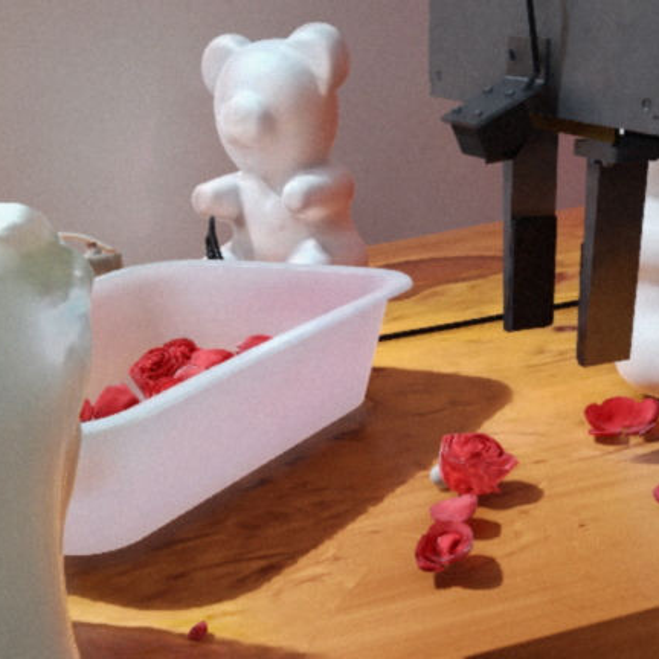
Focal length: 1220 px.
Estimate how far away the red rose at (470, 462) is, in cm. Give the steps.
Actual span ~ 3.2 cm
Opposite edges: (439, 460), (513, 466)
Apparent span = sqrt((513 - 439)**2 + (466 - 460)**2) = 74 px
Distance = focal length * actual span / apparent span = 1220 * 3.2 / 74 = 52.8 cm
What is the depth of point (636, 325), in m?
0.620
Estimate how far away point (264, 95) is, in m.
0.899
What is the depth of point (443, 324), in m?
0.807
